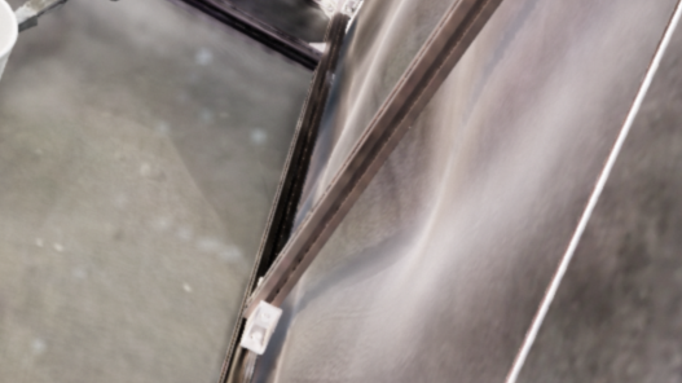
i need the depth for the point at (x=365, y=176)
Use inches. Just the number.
22.0
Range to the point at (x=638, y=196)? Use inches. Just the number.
10.7
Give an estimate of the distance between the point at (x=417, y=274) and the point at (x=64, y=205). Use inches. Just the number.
13.2
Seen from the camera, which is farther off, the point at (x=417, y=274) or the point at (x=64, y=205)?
point at (x=64, y=205)
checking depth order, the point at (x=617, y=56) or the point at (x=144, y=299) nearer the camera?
point at (x=617, y=56)
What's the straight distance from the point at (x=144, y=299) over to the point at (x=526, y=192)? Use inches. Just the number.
15.1
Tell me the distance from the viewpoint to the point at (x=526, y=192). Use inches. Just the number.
14.0
